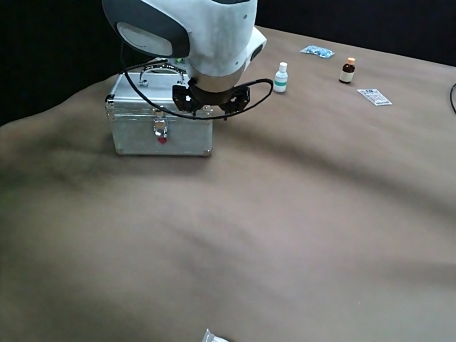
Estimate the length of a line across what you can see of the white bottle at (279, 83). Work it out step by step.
Real size ≈ 7.0 cm
Endpoints: (278, 92), (282, 72)
Size in pixels = √((282 - 278)² + (92 - 72)²) = 20 px
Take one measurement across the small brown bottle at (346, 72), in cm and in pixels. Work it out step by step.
Real size ≈ 7.1 cm
Endpoints: (344, 83), (349, 64)
Size in pixels = √((349 - 344)² + (83 - 64)²) = 20 px
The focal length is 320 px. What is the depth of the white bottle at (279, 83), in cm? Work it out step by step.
Distance from the camera = focal length × real size / size in pixels = 320 × 7.0 / 20 = 112.0 cm
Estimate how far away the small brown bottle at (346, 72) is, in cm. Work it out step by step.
Distance from the camera = focal length × real size / size in pixels = 320 × 7.1 / 20 = 113.6 cm
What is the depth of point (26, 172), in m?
0.751
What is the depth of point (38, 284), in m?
0.539
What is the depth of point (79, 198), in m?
0.696
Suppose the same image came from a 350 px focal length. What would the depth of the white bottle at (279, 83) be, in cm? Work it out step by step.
Distance from the camera = focal length × real size / size in pixels = 350 × 7.0 / 20 = 122.5 cm
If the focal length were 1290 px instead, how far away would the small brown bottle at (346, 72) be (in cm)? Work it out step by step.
Distance from the camera = focal length × real size / size in pixels = 1290 × 7.1 / 20 = 457.9 cm
